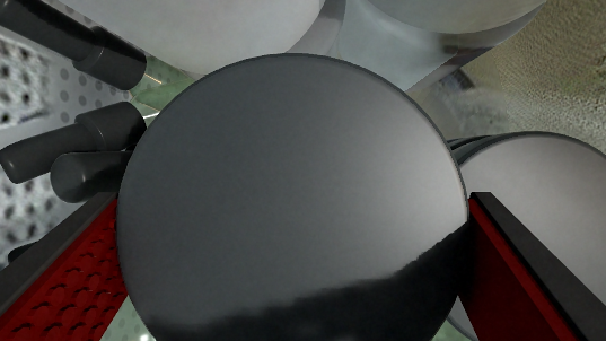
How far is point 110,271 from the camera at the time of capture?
0.246 feet

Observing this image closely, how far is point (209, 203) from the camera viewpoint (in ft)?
0.238

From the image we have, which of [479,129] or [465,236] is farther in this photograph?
[479,129]

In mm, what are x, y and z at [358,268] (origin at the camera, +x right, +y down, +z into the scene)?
(12, 21, 72)

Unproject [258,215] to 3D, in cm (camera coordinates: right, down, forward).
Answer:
(-0.9, 1.0, 7.2)

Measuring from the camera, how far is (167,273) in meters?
0.074

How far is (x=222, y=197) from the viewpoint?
0.072m

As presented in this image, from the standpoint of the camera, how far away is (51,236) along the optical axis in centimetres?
6.7

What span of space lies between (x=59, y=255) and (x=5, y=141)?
89 mm

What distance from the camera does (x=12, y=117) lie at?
0.411 ft

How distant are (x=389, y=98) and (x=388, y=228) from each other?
0.091 feet

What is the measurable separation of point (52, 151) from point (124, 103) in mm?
37

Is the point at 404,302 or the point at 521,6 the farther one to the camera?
the point at 521,6

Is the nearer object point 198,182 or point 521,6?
point 198,182

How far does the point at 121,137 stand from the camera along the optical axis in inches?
5.84

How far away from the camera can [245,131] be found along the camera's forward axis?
0.071 metres

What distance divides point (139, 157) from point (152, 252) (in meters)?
0.021
